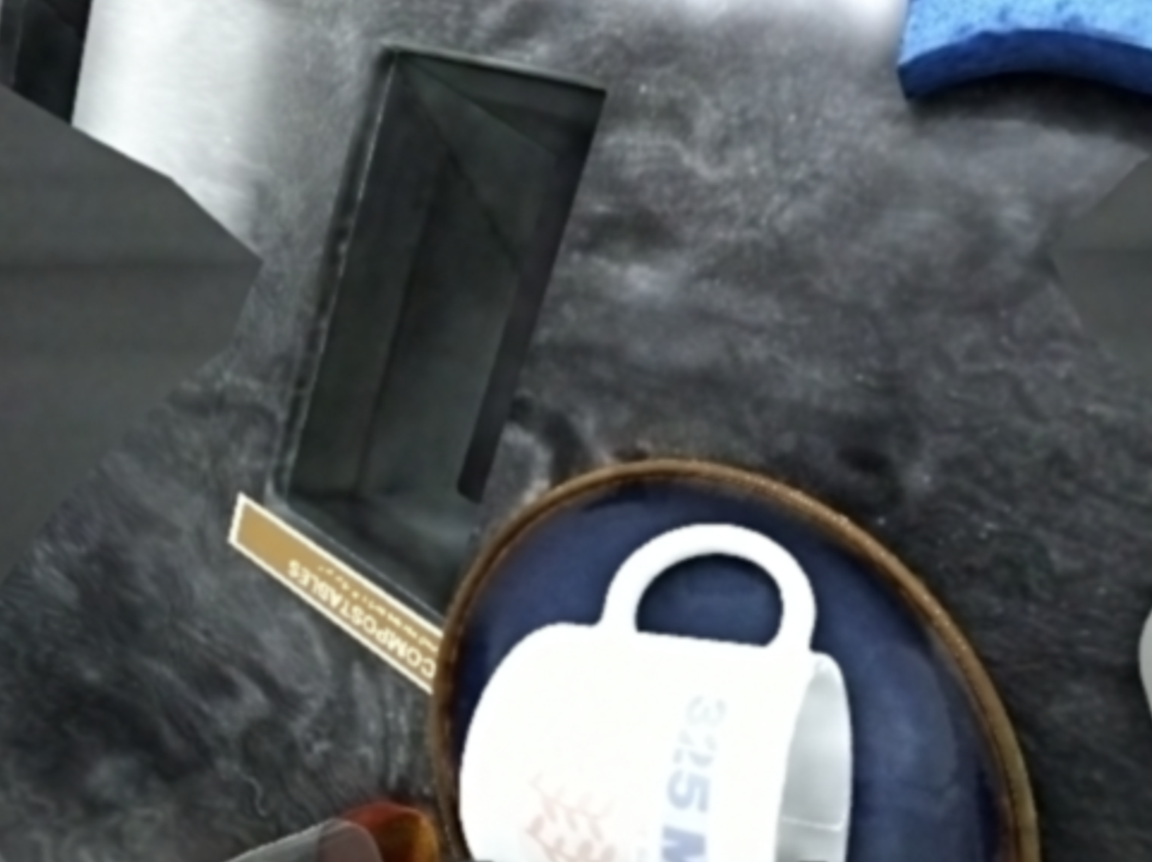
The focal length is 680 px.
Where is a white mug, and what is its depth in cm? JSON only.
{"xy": [645, 786], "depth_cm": 17.0}
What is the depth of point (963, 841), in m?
0.204
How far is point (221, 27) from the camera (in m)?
0.400
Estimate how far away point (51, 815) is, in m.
0.354
